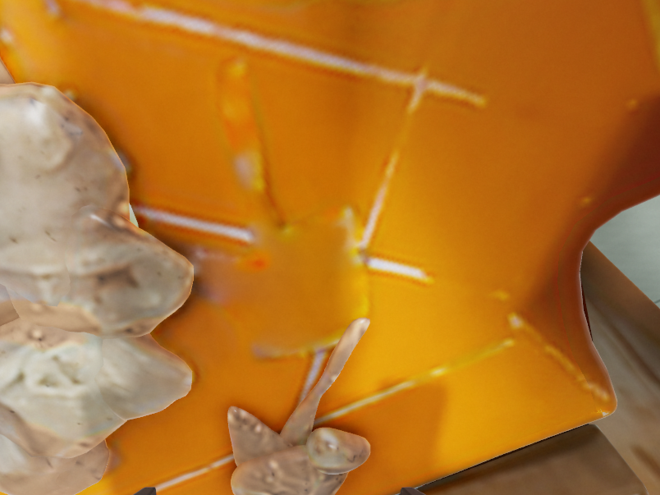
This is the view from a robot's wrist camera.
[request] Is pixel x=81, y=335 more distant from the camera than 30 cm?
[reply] no
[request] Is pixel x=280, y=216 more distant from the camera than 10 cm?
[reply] yes
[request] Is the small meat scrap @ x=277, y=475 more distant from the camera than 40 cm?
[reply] no
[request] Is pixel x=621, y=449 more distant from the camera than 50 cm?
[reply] no
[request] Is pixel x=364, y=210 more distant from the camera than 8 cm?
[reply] yes
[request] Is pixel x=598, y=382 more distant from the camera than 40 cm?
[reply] no
